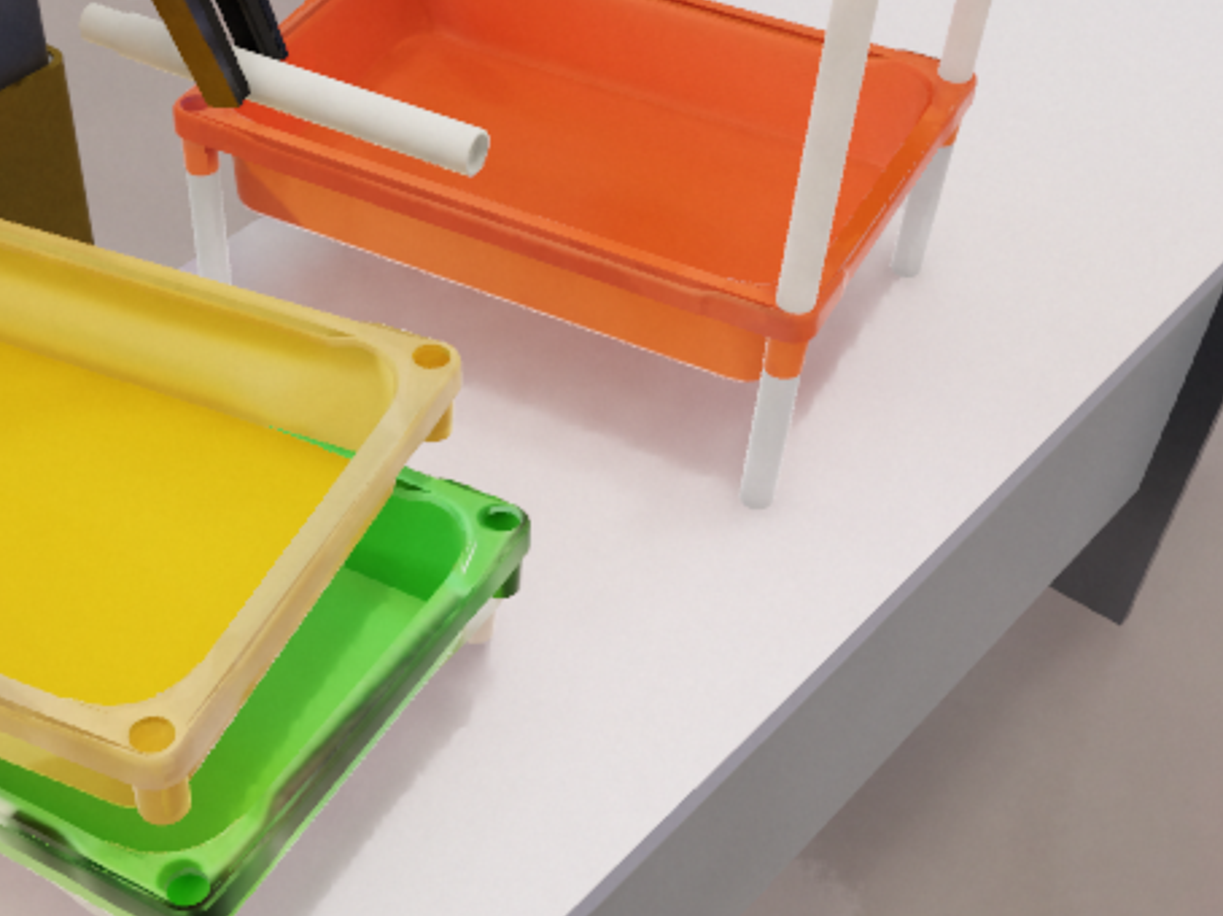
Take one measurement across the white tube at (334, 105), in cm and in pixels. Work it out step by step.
Actual size: about 12.7 cm
Endpoints: (245, 75), (485, 156)
Apparent size = sqrt((485 - 245)^2 + (156 - 75)^2) = 253 px
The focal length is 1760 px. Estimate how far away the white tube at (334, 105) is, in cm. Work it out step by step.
Depth = focal length * actual size / apparent size = 1760 * 12.7 / 253 = 88.3 cm
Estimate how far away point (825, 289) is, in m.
1.015
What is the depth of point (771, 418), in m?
1.058
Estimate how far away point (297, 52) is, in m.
1.221
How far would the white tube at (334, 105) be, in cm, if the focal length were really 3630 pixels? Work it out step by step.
Depth = focal length * actual size / apparent size = 3630 * 12.7 / 253 = 182.2 cm
